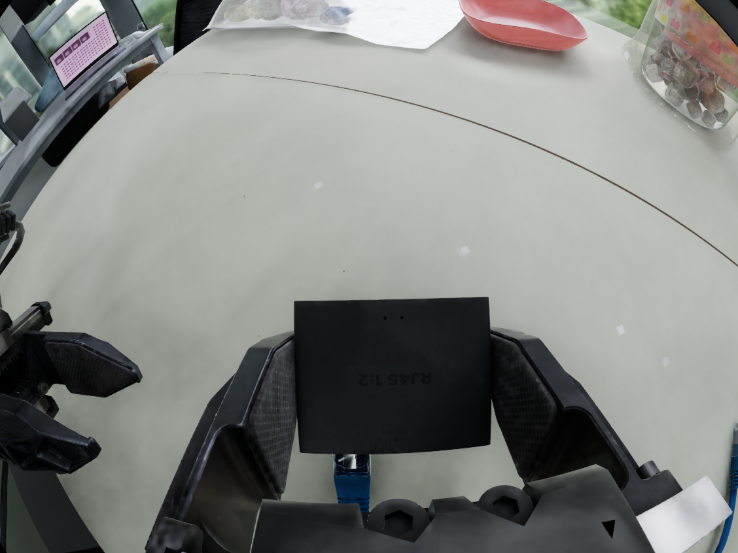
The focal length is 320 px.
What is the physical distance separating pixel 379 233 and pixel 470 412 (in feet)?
0.365

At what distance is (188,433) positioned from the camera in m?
0.138

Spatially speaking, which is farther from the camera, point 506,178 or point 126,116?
point 126,116

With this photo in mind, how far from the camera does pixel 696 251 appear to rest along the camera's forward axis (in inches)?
5.37

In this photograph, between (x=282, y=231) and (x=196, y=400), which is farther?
(x=282, y=231)

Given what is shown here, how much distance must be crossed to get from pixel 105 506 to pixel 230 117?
31.8cm

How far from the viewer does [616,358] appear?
0.406 feet

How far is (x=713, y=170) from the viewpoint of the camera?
0.161 metres

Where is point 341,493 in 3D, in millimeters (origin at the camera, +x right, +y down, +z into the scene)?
(-10, 69, 87)

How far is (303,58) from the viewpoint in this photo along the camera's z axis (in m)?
0.279

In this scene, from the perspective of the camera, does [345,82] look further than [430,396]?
Yes

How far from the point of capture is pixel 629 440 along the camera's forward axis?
4.13 inches

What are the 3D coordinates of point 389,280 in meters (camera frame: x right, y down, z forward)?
(0.010, 0.002, 0.159)

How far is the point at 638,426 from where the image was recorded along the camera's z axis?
0.107 m

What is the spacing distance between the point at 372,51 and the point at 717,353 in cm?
37.7

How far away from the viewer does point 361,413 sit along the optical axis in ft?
0.274

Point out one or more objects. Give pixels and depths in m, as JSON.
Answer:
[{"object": "small black box", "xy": [364, 384], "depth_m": 0.085}]
